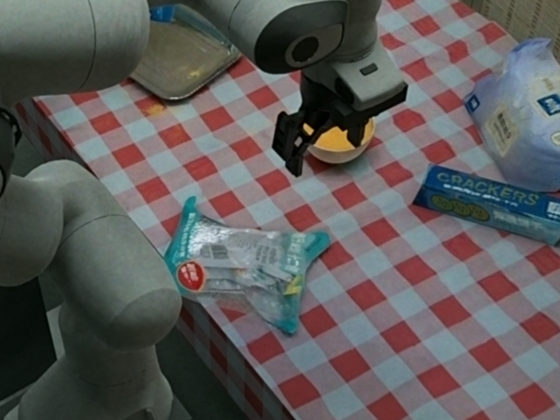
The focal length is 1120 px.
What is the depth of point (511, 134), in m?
1.757
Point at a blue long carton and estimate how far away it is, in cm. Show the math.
Location: (526, 206)
Edge pixels: (487, 226), (500, 182)
Size in pixels = sqrt((500 - 487)^2 + (226 - 182)^2) = 46 px
Physical size: about 7.0 cm
Depth = focal length * physical size / size in pixels = 1120 * 7.0 / 46 = 170.4 cm
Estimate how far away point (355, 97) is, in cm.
121.1
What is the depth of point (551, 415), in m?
1.491
